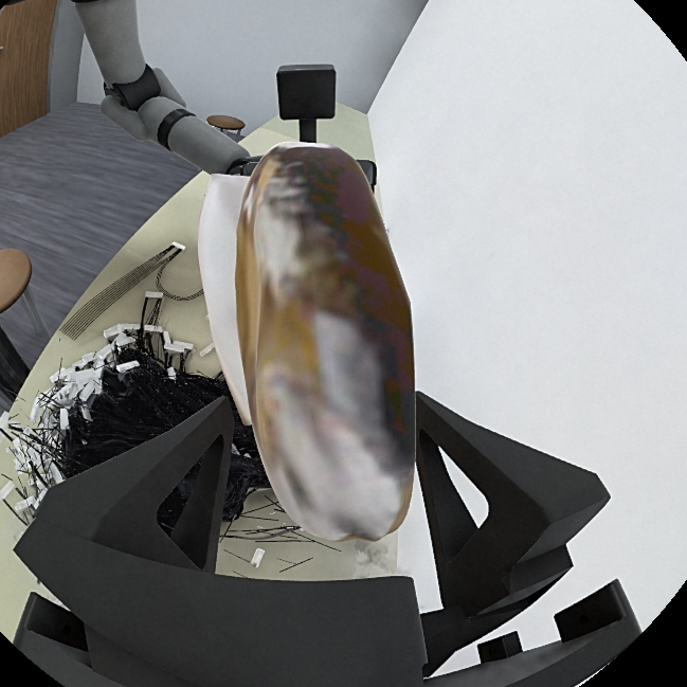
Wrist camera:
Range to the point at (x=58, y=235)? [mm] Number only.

1120

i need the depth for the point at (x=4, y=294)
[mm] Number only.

490

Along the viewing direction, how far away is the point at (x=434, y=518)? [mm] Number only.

88

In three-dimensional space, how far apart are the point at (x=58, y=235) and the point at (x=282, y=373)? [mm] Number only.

1981

